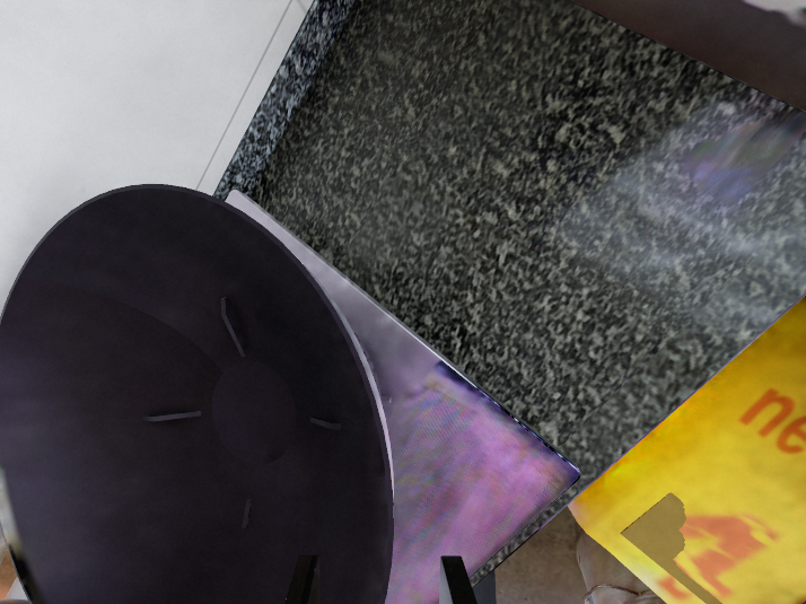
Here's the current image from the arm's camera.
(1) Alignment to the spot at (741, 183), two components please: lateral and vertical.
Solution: right by 308 millimetres, up by 189 millimetres
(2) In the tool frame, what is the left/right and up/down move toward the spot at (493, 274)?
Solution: right by 124 millimetres, up by 116 millimetres
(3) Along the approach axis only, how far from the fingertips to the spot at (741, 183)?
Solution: 182 millimetres
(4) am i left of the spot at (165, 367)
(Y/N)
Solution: N
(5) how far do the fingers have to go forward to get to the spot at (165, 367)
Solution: 188 millimetres
